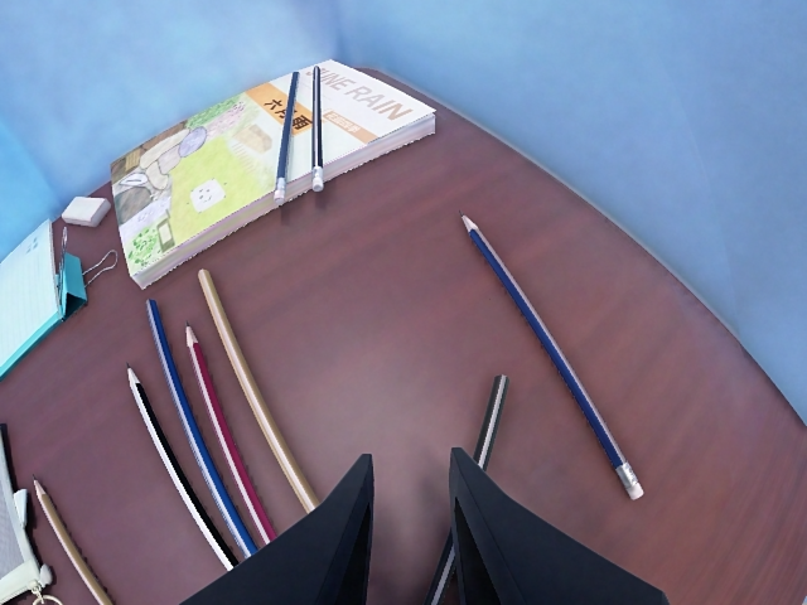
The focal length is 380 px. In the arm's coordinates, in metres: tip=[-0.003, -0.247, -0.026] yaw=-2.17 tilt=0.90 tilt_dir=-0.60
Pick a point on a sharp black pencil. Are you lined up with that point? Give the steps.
Sharp black pencil: at (146, 412)
Going straight down, the gripper lands at: (409, 481)
Gap right in the picture ≈ -0.132 m
Gap up in the picture ≈ 0.021 m
Picture right, in the arm's axes = (cos(yaw), sin(yaw)) = (cos(-2.17), sin(-2.17)) = (-0.564, -0.826)
Picture up, in the arm's axes = (-sin(yaw), cos(yaw)) = (0.826, -0.564)
Move = gap right * picture right + gap up * picture up = -0.132 * (-0.564, -0.826) + 0.021 * (0.826, -0.564) = (0.092, 0.097) m
Target = tip + move = (-0.003, -0.247) + (0.092, 0.097) = (0.089, -0.150) m
Distance to move = sqrt(0.092^2 + 0.097^2) = 0.134 m
Lined up (within 0.02 m)? 0.134 >= 0.02, so no
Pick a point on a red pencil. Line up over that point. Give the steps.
Red pencil: at (222, 439)
Going straight down, the gripper lands at: (409, 481)
Gap right in the picture ≈ -0.085 m
Gap up in the picture ≈ 0.012 m
Picture right, in the arm's axes = (cos(yaw), sin(yaw)) = (cos(-2.17), sin(-2.17)) = (-0.564, -0.826)
Picture up, in the arm's axes = (-sin(yaw), cos(yaw)) = (0.826, -0.564)
Move = gap right * picture right + gap up * picture up = -0.085 * (-0.564, -0.826) + 0.012 * (0.826, -0.564) = (0.058, 0.063) m
Target = tip + move = (-0.003, -0.247) + (0.058, 0.063) = (0.055, -0.184) m
Distance to move = sqrt(0.058^2 + 0.063^2) = 0.086 m
Lined up already (within 0.02 m)? 0.086 >= 0.02, so no
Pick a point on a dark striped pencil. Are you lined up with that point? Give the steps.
Dark striped pencil: at (482, 445)
Going straight down, the gripper lands at: (409, 481)
Gap right in the picture ≈ 0.031 m
Gap up in the picture ≈ 0.014 m
Picture right, in the arm's axes = (cos(yaw), sin(yaw)) = (cos(-2.17), sin(-2.17)) = (-0.564, -0.826)
Picture up, in the arm's axes = (-sin(yaw), cos(yaw)) = (0.826, -0.564)
Move = gap right * picture right + gap up * picture up = 0.031 * (-0.564, -0.826) + 0.014 * (0.826, -0.564) = (-0.006, -0.034) m
Target = tip + move = (-0.003, -0.247) + (-0.006, -0.034) = (-0.009, -0.281) m
Distance to move = sqrt((-0.006)^2 + (-0.034)^2) = 0.035 m
Lined up (within 0.02 m)? 0.035 >= 0.02, so no
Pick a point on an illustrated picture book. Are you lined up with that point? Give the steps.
Illustrated picture book: at (207, 189)
Going straight down, the gripper lands at: (409, 481)
Gap right in the picture ≈ -0.134 m
Gap up in the picture ≈ 0.170 m
Picture right, in the arm's axes = (cos(yaw), sin(yaw)) = (cos(-2.17), sin(-2.17)) = (-0.564, -0.826)
Picture up, in the arm's axes = (-sin(yaw), cos(yaw)) = (0.826, -0.564)
Move = gap right * picture right + gap up * picture up = -0.134 * (-0.564, -0.826) + 0.170 * (0.826, -0.564) = (0.216, 0.015) m
Target = tip + move = (-0.003, -0.247) + (0.216, 0.015) = (0.213, -0.232) m
Distance to move = sqrt(0.216^2 + 0.015^2) = 0.217 m
Lined up (within 0.02 m)? 0.217 >= 0.02, so no
